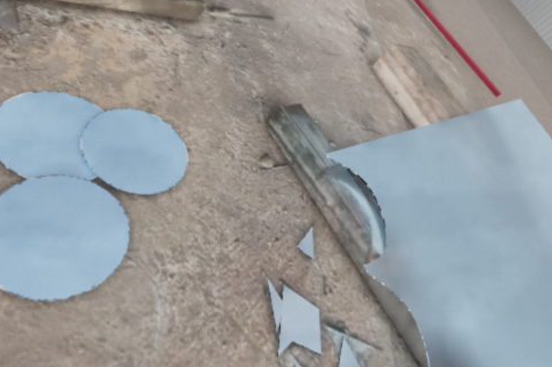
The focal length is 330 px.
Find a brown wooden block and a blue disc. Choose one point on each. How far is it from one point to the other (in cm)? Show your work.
Brown wooden block: pixel (423, 103), depth ≈ 76.4 cm
Blue disc: pixel (34, 238), depth ≈ 28.3 cm
Gap in the image plane ≈ 62.0 cm
Depth gap = 76.4 - 28.3 = 48.1 cm
Straight-line distance = sqrt(gap in the image plane^2 + depth gap^2) = sqrt(62.0^2 + 48.1^2) = 78.5 cm
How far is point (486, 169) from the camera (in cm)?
67.0
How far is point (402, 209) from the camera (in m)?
0.446
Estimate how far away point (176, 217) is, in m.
0.362
